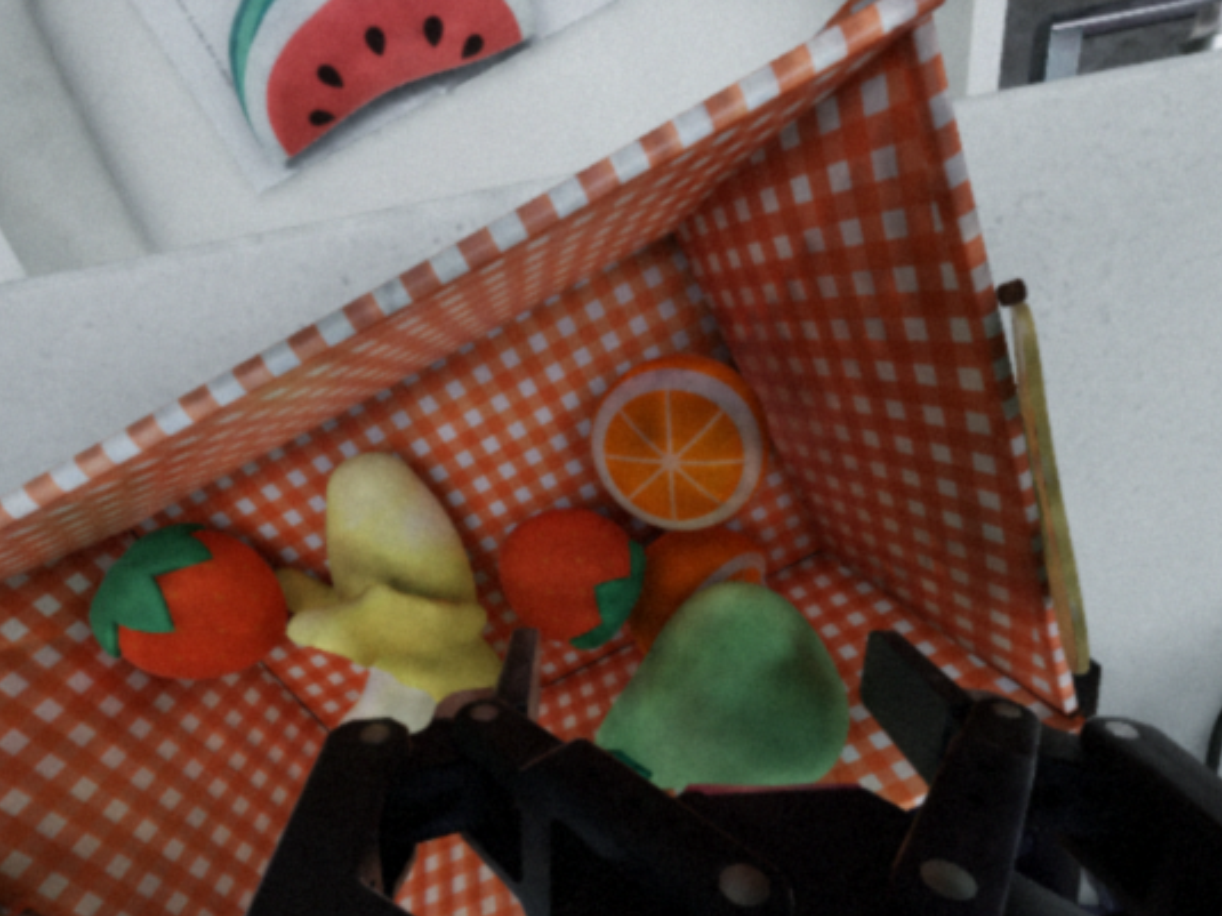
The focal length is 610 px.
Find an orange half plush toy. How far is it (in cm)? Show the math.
Location: (656, 428)
Endpoints: (589, 442), (769, 442)
Size in pixels = 769 - 589 = 180 px
Actual size ≈ 5.4 cm
Depth = focal length * actual size / size in pixels = 610 * 5.4 / 180 = 18.3 cm
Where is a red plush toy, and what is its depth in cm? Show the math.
Location: (588, 563)
Endpoints: (509, 533), (630, 614)
Size in pixels = sqrt((630 - 509)^2 + (614 - 533)^2) = 146 px
Actual size ≈ 4.8 cm
Depth = focal length * actual size / size in pixels = 610 * 4.8 / 146 = 20.1 cm
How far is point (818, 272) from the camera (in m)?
0.145
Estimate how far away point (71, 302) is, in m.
0.177
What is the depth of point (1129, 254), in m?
0.214
